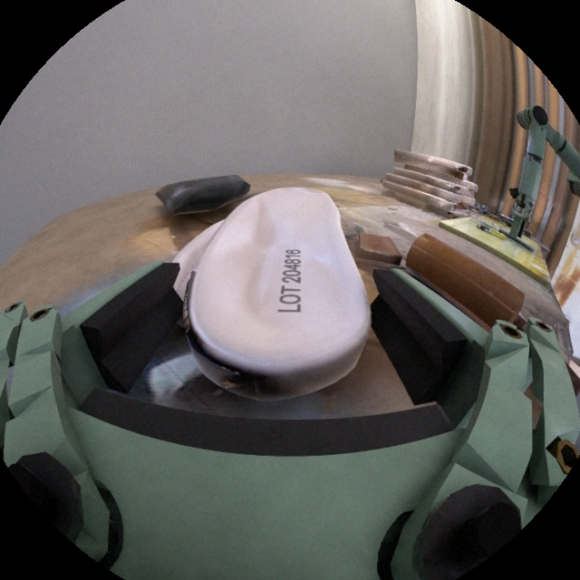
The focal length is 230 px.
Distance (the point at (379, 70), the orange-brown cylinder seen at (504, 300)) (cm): 147.4
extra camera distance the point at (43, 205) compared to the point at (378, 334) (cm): 35.3
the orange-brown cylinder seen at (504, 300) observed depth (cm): 10.9
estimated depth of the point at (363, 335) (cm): 7.0
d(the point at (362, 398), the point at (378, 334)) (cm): 3.8
